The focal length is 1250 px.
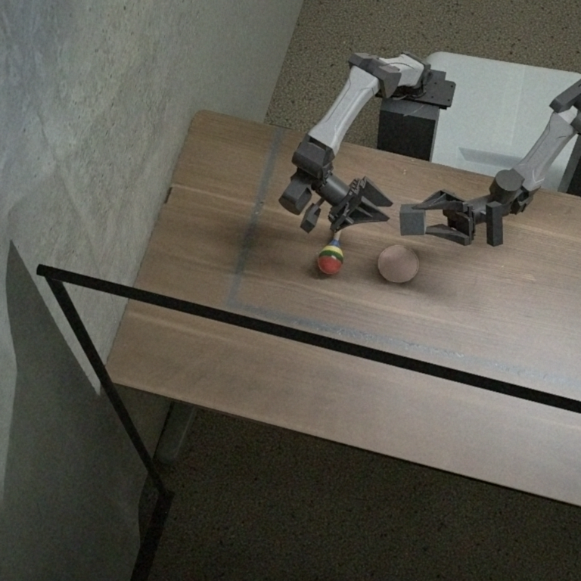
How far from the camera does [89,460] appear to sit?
2.78 metres

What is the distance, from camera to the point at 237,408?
109.53 inches

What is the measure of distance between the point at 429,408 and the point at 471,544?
0.89 m

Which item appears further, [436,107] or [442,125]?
[442,125]

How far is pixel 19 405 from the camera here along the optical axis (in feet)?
7.08

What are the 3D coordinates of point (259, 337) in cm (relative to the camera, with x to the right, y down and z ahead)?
(-7.0, 10.6, 284.5)

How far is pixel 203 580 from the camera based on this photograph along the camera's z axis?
348.6 centimetres

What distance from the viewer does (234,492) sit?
11.744 ft

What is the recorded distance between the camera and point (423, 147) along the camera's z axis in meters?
3.19

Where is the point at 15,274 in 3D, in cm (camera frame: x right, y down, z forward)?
(-46.4, -2.7, 211.3)

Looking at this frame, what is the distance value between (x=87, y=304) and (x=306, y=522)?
1.24 meters

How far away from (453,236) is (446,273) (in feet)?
0.71

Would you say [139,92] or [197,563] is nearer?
[139,92]

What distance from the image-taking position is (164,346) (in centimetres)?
284.2

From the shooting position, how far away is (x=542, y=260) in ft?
9.51

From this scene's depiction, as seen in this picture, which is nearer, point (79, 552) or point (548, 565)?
point (79, 552)

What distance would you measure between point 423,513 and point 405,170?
1.07 m
